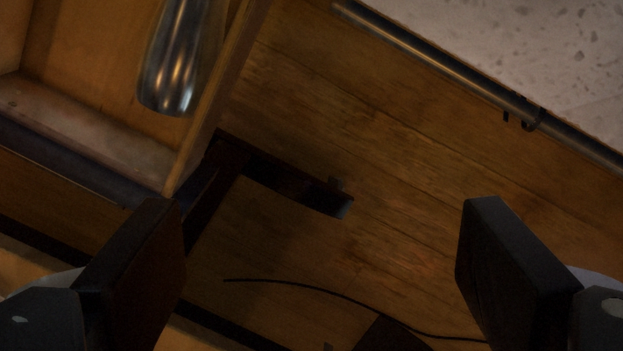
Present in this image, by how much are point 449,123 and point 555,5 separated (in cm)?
98.4

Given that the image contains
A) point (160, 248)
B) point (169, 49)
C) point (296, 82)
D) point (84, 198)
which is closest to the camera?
point (160, 248)

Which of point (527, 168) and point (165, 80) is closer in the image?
point (165, 80)

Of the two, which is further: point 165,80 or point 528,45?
point 165,80

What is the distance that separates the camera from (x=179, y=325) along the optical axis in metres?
0.58

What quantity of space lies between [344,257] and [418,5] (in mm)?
1190

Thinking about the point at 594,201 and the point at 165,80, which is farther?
the point at 594,201

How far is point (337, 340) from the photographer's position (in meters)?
1.51

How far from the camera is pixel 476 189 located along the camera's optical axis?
125.1 cm

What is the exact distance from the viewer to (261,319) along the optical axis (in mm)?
1516

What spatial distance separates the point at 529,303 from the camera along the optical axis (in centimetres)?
7.3

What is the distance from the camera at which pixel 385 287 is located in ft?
4.62

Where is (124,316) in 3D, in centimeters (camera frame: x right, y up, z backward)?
(-3.0, -2.3, -7.7)

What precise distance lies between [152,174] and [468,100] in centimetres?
84.4

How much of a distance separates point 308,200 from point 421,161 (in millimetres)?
324

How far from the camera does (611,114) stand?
0.819ft

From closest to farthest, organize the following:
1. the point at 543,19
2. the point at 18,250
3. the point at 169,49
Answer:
the point at 543,19 < the point at 169,49 < the point at 18,250

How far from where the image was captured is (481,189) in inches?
49.15

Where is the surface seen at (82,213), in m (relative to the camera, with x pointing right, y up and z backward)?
(-0.686, -0.115, -1.433)

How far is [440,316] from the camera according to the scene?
4.684 feet

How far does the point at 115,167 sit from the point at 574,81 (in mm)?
476

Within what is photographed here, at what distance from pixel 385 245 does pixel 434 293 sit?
0.706ft

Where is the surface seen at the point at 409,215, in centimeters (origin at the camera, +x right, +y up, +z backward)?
(26.8, -10.9, -130.4)
